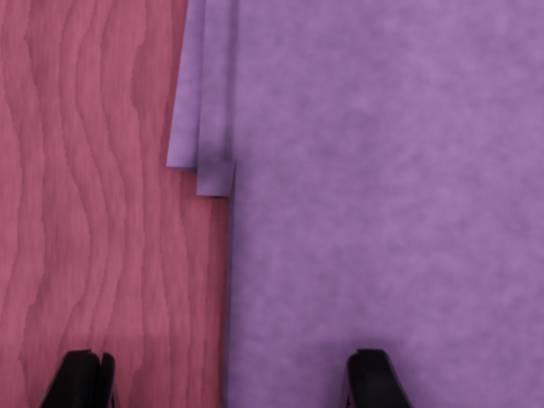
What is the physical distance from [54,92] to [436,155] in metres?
0.076

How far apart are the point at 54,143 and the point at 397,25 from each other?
0.071m

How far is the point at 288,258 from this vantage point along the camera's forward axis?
14.8 cm

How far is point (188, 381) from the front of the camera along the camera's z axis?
0.156 meters

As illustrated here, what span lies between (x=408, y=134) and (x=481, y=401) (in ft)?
0.163

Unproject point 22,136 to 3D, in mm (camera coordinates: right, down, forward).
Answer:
(-50, -14, 157)

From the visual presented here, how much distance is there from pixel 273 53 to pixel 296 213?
0.098 feet

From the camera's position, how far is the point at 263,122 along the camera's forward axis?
0.483ft

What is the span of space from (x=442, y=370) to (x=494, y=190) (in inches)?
1.33

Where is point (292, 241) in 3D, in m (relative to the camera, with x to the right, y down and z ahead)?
(0.004, 0.007, 0.148)

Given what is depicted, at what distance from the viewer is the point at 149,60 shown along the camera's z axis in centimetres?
15.7

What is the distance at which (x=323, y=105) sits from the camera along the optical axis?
147 mm

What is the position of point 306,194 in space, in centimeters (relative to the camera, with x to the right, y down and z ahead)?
(0.6, -0.2, 14.7)

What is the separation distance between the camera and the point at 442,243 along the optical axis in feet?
0.482

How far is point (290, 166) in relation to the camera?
147mm

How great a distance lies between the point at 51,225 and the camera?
157 mm

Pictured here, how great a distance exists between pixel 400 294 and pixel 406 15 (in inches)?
2.00

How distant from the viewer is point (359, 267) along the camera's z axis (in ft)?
0.484
